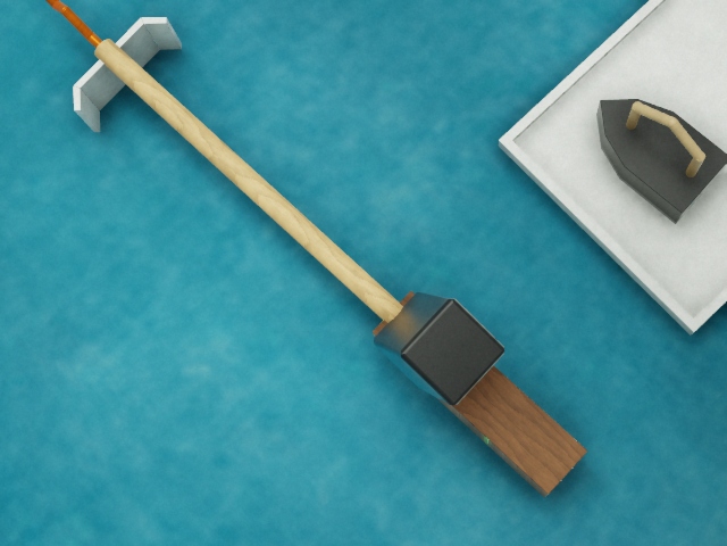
The iron at (x=648, y=143) is how far from the camera? A rough figure will do. Reply in plain English.
Answer: Close to 52 centimetres.
If I drew a straight line from the spot at (x=21, y=179) to the iron at (x=648, y=143), how long would it be? A rough figure will do. Reply in plain English.
Answer: I'd say 26 centimetres.
Give me the depth of the spot at (x=710, y=198). A rough figure will do. Reply in plain English.
Answer: Depth: 53 centimetres.
Straight-line distance, the spot at (x=58, y=222) to the spot at (x=710, y=198)? A rough figure will do. Reply in plain English.
Answer: Estimated: 27 centimetres.
Estimate how far from the lens the spot at (x=209, y=399) is. A rough figure will do. Reply in plain English.
Answer: 54 centimetres.
What's the distance from my viewpoint to the spot at (x=21, y=179)? A rough figure will do. Reply in plain English.
Answer: Close to 57 centimetres.
Estimate how far from the lens the spot at (x=9, y=327) is. A rough figure will do. Reply in plain English.
Answer: Depth: 55 centimetres.
Straight-line distance, the spot at (x=442, y=496) to the spot at (x=209, y=399)? A rough figure will do. Reply in plain English.
Answer: They're about 10 centimetres apart.
